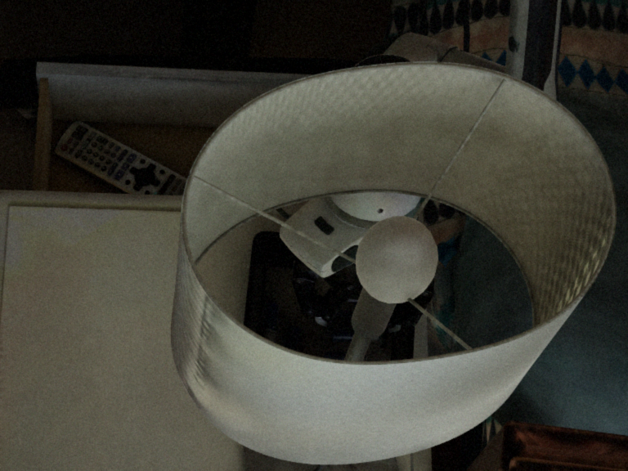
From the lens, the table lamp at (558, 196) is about 119 cm away.
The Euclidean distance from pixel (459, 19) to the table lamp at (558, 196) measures 81 cm.
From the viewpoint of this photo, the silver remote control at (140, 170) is 189 cm away.
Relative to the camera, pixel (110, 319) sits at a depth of 166 cm.
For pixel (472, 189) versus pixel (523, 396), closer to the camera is pixel (472, 189).
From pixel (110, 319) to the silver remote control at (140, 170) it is 28 cm.
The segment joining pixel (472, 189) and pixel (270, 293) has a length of 43 cm.
